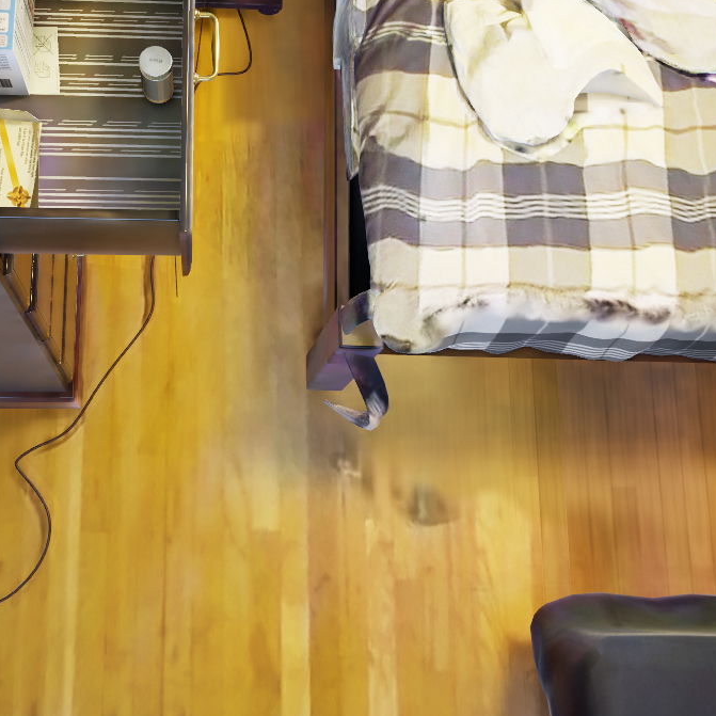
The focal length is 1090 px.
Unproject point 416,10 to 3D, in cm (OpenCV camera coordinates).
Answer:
(10.9, -64.9, 201.7)

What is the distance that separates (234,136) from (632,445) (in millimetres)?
1183

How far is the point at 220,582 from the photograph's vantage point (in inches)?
92.86

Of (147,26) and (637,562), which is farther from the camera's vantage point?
(637,562)

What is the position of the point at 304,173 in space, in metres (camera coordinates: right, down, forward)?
(-0.128, -0.441, 2.582)

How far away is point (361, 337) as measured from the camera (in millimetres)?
2015

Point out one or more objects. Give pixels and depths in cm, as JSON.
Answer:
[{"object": "crumpled cloth", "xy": [559, 34], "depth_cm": 197.7}, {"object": "printed cardboard", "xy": [42, 84], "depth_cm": 149.5}]

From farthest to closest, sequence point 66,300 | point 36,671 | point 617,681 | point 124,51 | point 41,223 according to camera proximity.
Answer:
point 36,671 > point 66,300 > point 617,681 > point 124,51 > point 41,223

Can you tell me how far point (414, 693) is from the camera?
237.4 cm

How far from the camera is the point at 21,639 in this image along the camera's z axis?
2272 mm

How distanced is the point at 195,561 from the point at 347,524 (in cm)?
34.2

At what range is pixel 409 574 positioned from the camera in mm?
2424

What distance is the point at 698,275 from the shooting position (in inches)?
78.88

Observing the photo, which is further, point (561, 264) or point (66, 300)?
point (66, 300)

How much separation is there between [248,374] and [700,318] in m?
0.983

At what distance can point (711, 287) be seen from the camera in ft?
6.584

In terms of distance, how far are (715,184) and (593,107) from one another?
26.4 cm

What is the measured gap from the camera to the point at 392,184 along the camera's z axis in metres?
1.956
